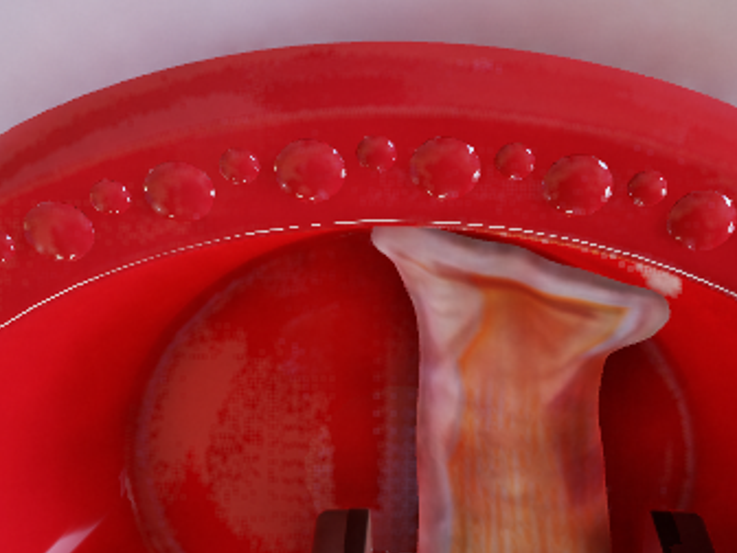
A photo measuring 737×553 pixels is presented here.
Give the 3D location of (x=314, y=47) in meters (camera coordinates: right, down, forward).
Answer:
(-0.004, -0.018, 0.090)

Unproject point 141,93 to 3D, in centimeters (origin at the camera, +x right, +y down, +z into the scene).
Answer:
(-1.8, -1.4, 9.1)

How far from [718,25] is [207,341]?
76mm

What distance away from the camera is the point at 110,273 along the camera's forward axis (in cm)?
9.7

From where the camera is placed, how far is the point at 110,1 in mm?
135

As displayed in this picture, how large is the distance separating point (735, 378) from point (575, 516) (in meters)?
0.03

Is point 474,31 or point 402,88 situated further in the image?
point 474,31

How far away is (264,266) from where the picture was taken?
0.15 meters

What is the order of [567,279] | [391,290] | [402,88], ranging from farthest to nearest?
[391,290] > [567,279] > [402,88]

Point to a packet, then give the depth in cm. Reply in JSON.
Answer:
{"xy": [538, 446], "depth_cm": 14.1}

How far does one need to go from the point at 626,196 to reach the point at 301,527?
94 mm

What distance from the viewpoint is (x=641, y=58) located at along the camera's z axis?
13.5 cm

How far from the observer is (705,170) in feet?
0.29

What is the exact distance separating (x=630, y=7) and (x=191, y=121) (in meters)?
0.06

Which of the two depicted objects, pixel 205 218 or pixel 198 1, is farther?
pixel 198 1

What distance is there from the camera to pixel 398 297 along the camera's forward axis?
0.15 metres

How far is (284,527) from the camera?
169 millimetres

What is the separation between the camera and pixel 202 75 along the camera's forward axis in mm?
91
